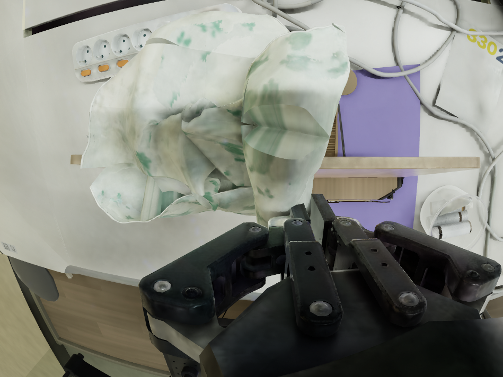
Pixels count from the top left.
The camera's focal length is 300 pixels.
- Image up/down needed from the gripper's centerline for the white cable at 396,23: Up.
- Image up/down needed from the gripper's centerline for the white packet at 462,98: Up.
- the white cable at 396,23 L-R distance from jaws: Right 19.8 cm.
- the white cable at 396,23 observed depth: 40.4 cm.
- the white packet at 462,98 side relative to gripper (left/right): Right.
